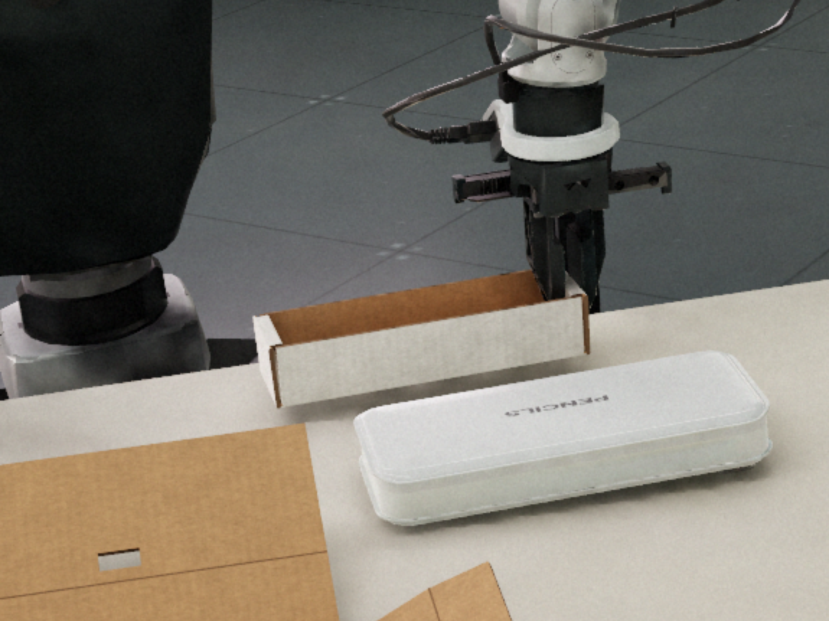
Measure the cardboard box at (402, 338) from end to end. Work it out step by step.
Actual size ~ 18.3 cm
Endpoints: (259, 362), (588, 308)
Size in the image = sqrt((588 - 259)**2 + (362 - 308)**2) = 333 px
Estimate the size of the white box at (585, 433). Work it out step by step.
Actual size ~ 20.6 cm
Endpoints: (360, 470), (769, 403)
Size in the image = sqrt((769 - 360)**2 + (470 - 403)**2) = 414 px
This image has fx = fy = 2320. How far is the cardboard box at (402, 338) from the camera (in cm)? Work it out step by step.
Depth = focal length * actual size / size in the image = 2320 * 18.3 / 333 = 127.5 cm
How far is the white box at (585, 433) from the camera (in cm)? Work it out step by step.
Depth = focal length * actual size / size in the image = 2320 * 20.6 / 414 = 115.4 cm
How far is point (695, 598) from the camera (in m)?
1.05
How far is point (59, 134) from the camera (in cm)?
138.4
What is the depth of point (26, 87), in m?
1.36
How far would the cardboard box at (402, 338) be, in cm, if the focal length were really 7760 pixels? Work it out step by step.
Depth = focal length * actual size / size in the image = 7760 * 18.3 / 333 = 426.5 cm
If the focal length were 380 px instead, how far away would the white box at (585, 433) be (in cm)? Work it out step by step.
Depth = focal length * actual size / size in the image = 380 * 20.6 / 414 = 18.9 cm
